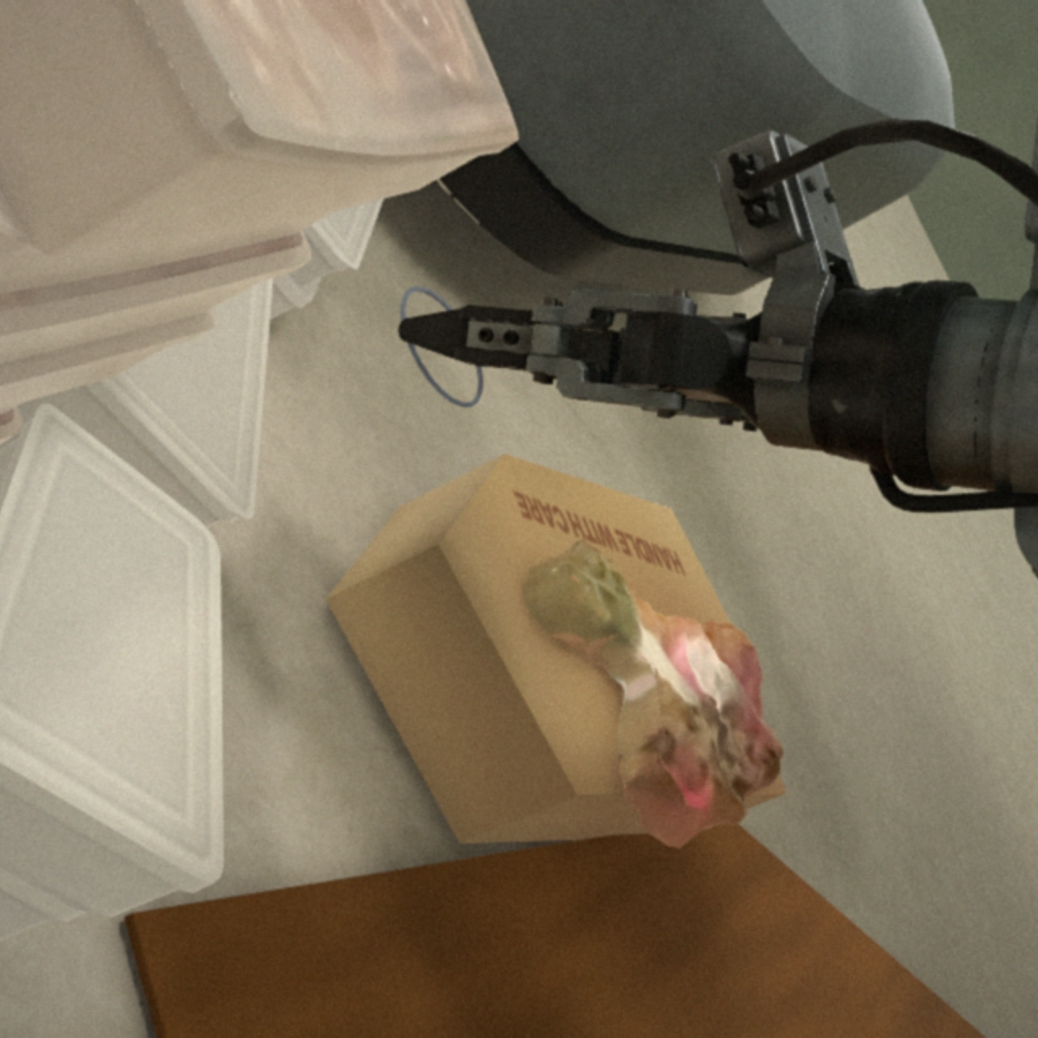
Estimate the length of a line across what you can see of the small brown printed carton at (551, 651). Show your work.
Actual span: about 15.4 cm
Edge pixels: (457, 478), (617, 771)
Apparent span = sqrt((617 - 457)^2 + (771 - 478)^2) = 334 px
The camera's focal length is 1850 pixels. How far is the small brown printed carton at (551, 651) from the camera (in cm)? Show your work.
Depth = focal length * actual span / apparent span = 1850 * 15.4 / 334 = 85.3 cm
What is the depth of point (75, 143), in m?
0.35
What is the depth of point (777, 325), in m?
0.61
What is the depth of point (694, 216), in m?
1.10
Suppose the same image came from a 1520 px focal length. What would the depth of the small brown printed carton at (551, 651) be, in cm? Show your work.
Depth = focal length * actual span / apparent span = 1520 * 15.4 / 334 = 70.1 cm
